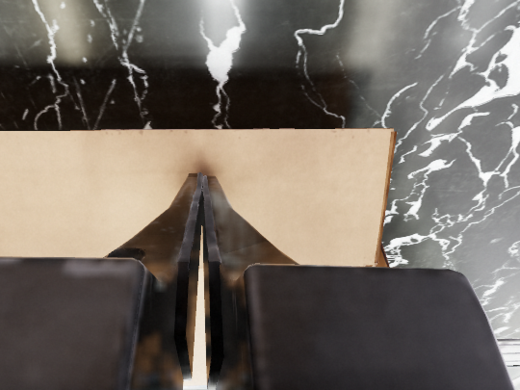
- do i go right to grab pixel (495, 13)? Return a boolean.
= true
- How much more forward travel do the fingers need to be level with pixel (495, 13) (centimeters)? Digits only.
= 5.3
